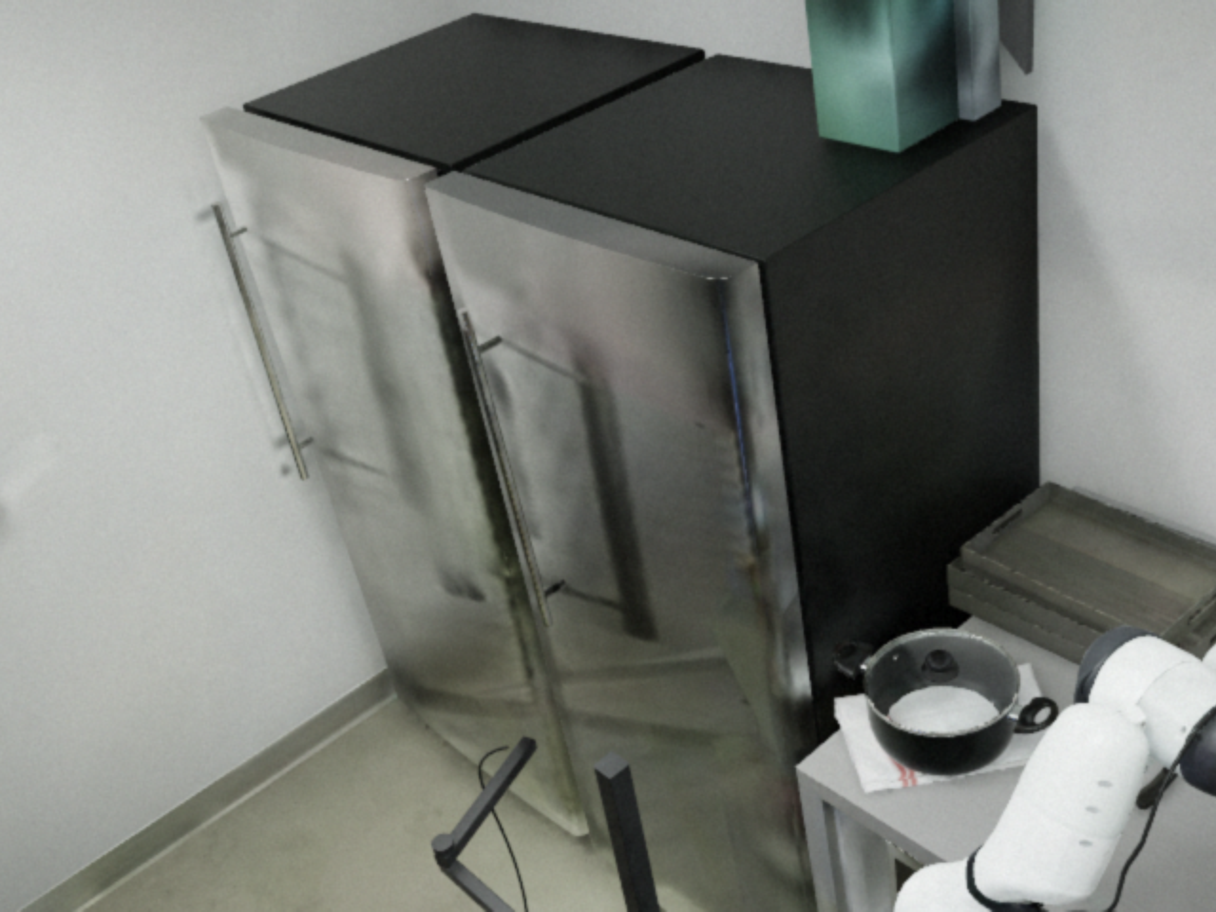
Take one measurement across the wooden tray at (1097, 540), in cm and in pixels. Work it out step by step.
Physical size ≈ 41.3 cm
Opposite edges: (992, 522), (1211, 611)
Size in the image = √((1211 − 992)² + (611 − 522)²) = 236 px
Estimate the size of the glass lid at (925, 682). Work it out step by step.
Physical size ≈ 24.7 cm
Opposite edges: (862, 682), (1020, 682)
Size in the image = 1020 − 862 = 158 px
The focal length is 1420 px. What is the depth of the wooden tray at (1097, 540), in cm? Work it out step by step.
Depth = focal length × physical size ÷ size in the image = 1420 × 41.3 ÷ 236 = 248.5 cm
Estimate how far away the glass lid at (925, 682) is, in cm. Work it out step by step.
Depth = focal length × physical size ÷ size in the image = 1420 × 24.7 ÷ 158 = 222.0 cm
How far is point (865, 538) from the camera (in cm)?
238.1
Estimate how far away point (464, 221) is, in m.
2.399
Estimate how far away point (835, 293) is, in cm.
212.1
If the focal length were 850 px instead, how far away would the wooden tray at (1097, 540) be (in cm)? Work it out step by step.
Depth = focal length × physical size ÷ size in the image = 850 × 41.3 ÷ 236 = 148.8 cm
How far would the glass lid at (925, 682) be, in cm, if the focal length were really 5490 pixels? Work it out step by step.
Depth = focal length × physical size ÷ size in the image = 5490 × 24.7 ÷ 158 = 858.2 cm
